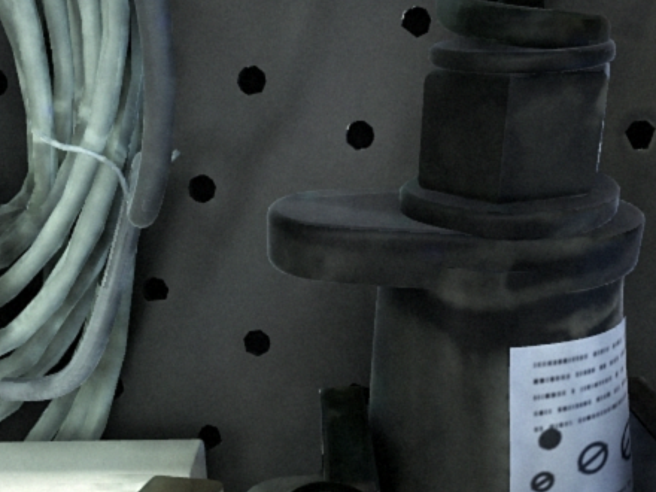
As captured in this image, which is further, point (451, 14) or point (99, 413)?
point (99, 413)

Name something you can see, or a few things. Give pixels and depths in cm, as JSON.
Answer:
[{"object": "coiled gray cable", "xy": [103, 39], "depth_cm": 18.4}]

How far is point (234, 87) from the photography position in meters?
0.203

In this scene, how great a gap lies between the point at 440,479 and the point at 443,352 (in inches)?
0.76

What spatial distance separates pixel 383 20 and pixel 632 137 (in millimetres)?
56

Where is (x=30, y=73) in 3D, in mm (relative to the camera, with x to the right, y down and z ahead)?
(-57, -33, 187)

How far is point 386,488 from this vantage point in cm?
14.3

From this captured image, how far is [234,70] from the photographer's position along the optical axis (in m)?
0.202

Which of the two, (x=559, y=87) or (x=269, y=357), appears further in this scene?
(x=269, y=357)

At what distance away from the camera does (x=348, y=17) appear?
0.648 ft

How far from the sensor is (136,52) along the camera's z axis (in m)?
0.190

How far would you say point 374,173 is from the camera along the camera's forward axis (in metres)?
0.202

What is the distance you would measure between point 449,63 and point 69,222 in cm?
9.8

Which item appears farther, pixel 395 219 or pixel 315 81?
pixel 315 81

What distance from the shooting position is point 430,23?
198 millimetres

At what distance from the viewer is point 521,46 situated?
0.121 m

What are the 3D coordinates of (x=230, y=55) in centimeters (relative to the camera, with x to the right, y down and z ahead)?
(-2.0, -3.9, 20.2)

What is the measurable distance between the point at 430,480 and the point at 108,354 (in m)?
0.098
